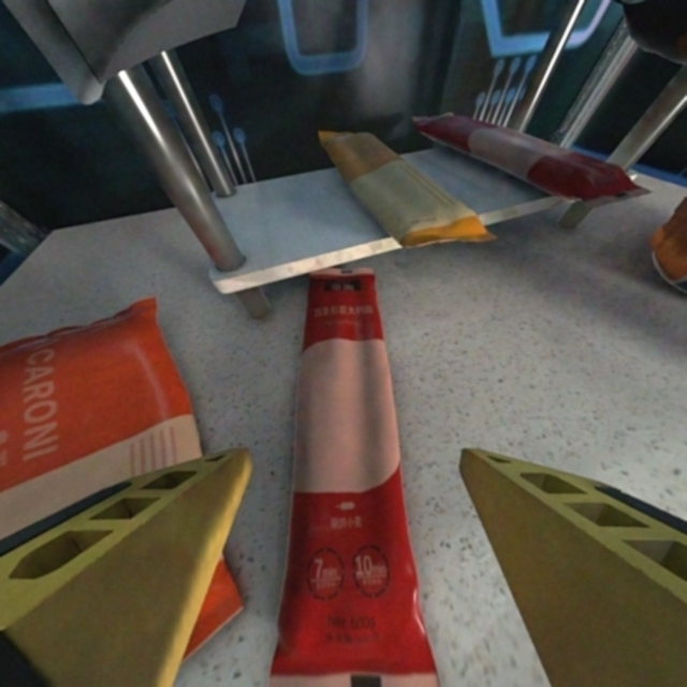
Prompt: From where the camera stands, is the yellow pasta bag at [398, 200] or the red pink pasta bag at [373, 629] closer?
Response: the red pink pasta bag

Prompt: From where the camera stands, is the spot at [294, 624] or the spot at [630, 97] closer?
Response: the spot at [294, 624]

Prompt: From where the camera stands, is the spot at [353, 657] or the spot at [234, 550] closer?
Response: the spot at [353, 657]

